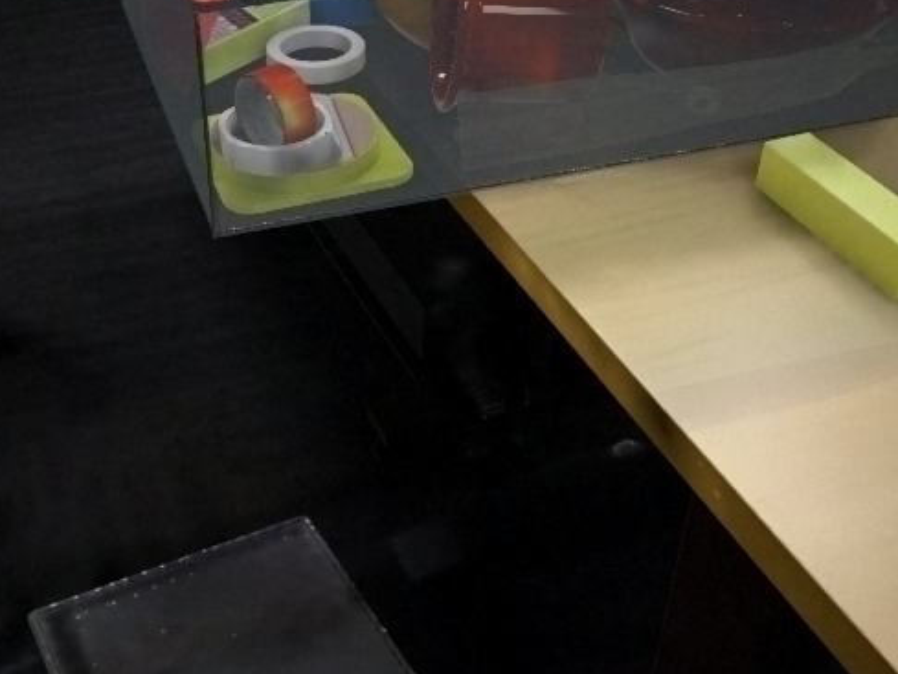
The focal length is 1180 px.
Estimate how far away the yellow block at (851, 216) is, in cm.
51.0
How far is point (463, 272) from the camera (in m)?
1.620
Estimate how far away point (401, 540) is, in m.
1.518
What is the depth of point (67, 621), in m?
1.234
